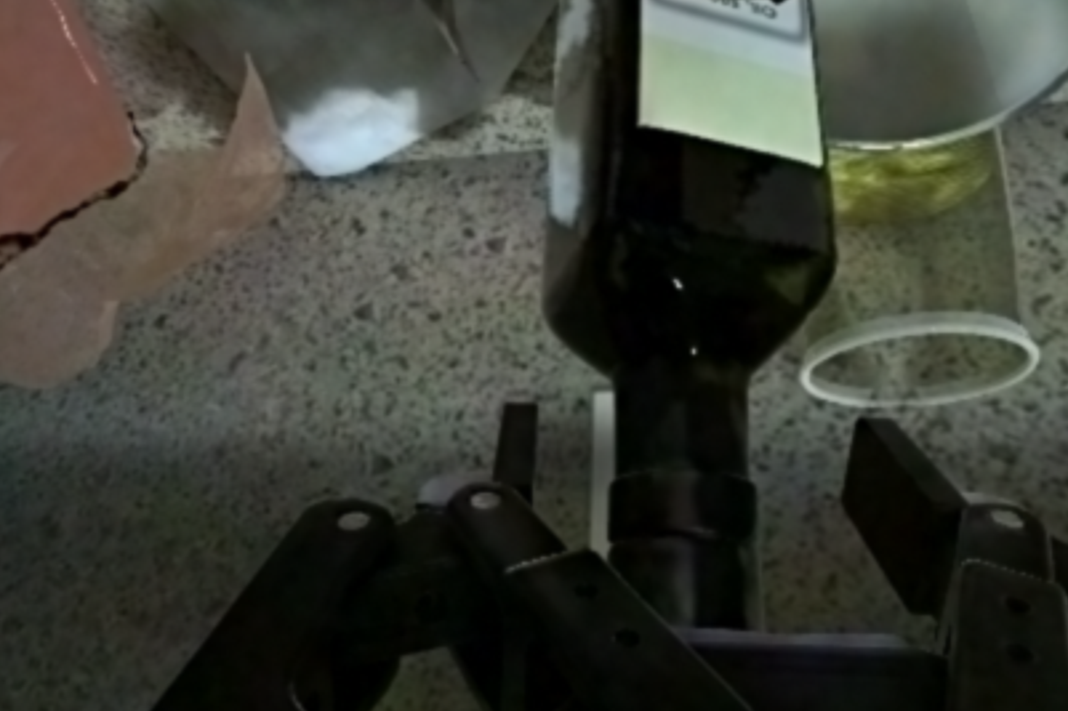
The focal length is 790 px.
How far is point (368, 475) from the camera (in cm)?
39.7
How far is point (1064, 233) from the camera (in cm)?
37.4
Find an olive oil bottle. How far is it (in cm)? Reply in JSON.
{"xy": [669, 163], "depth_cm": 15.6}
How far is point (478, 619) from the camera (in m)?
0.12
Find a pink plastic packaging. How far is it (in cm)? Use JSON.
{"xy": [11, 193], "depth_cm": 31.4}
